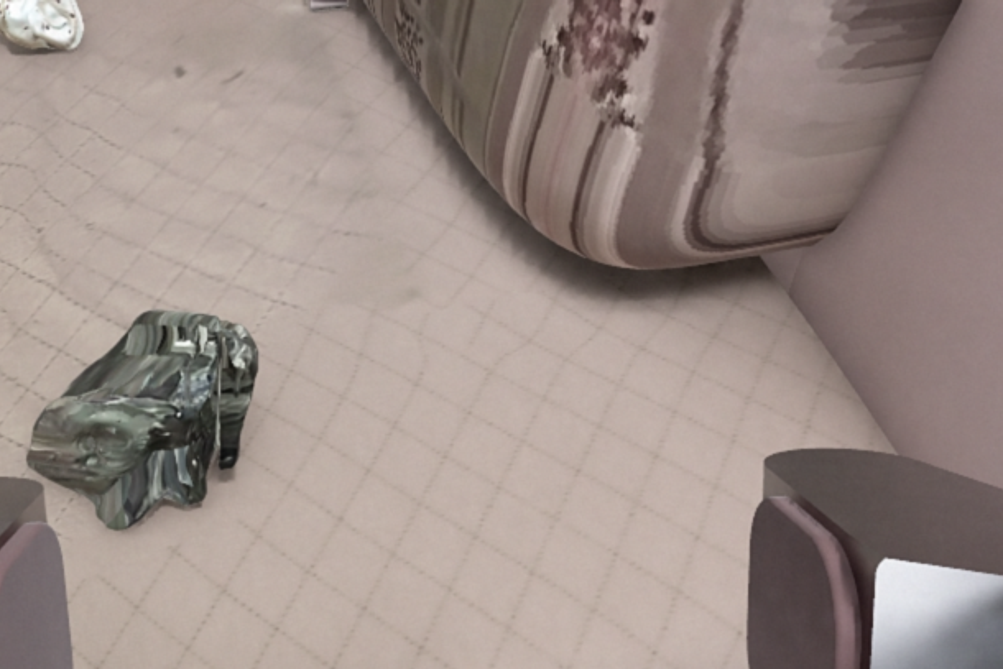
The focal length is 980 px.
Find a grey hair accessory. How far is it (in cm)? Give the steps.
Location: (168, 390)
Edges: (84, 494), (248, 330)
Apparent size = sqrt((248 - 84)**2 + (494 - 330)**2) = 232 px
True size ~ 12.8 cm
Distance = focal length * true size / apparent size = 980 * 12.8 / 232 = 54.1 cm
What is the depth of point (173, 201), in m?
0.68
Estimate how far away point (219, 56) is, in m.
0.78
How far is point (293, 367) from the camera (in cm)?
59.6
